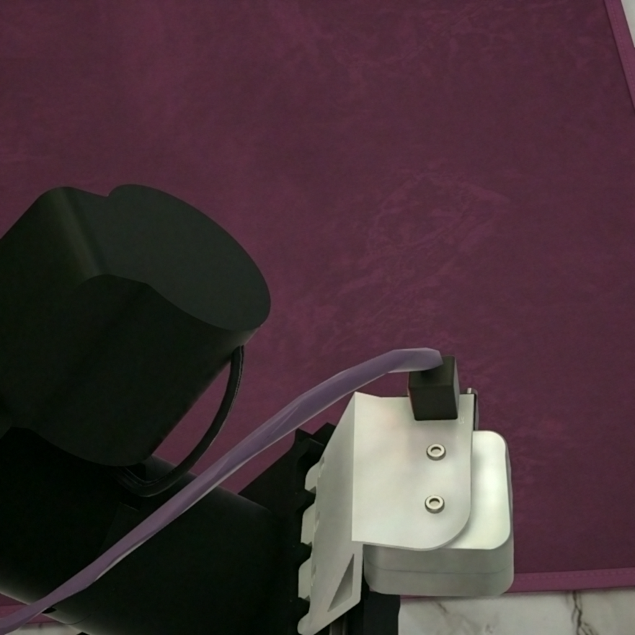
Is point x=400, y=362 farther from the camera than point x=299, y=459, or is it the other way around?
point x=299, y=459

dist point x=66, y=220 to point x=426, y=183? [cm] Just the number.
41.1

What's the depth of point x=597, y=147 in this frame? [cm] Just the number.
102.5

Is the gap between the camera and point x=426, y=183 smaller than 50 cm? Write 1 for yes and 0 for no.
0

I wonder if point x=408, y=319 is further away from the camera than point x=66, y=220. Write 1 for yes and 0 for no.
1

